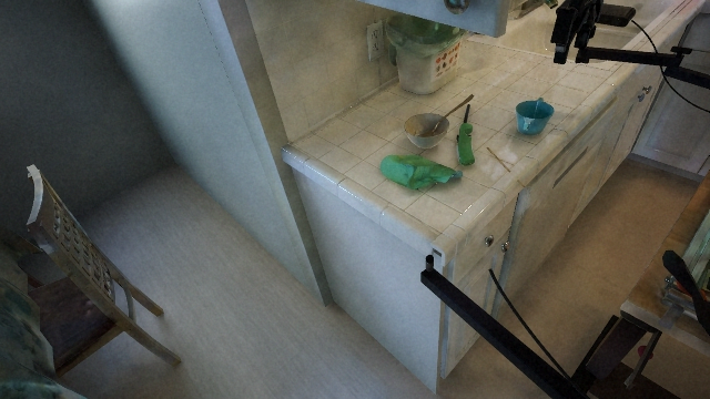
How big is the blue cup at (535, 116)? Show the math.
True size ≈ 10.1 cm
Edge pixels: (516, 116), (552, 116)
Apparent size = 552 - 516 = 36 px
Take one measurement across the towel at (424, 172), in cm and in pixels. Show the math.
True size ≈ 21.0 cm
Edge pixels: (381, 172), (462, 172)
Apparent size = 462 - 381 = 81 px
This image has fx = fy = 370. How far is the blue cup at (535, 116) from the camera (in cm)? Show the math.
Depth = focal length · true size / apparent size = 370 · 10.1 / 36 = 103.8 cm
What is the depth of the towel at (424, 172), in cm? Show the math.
Depth = focal length · true size / apparent size = 370 · 21.0 / 81 = 95.9 cm
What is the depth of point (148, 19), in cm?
132.5
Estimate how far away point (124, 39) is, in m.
1.78
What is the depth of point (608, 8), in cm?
91.8
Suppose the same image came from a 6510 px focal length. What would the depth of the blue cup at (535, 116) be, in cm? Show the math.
Depth = focal length · true size / apparent size = 6510 · 10.1 / 36 = 1826.4 cm
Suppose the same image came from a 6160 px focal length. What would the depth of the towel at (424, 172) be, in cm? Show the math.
Depth = focal length · true size / apparent size = 6160 · 21.0 / 81 = 1597.0 cm
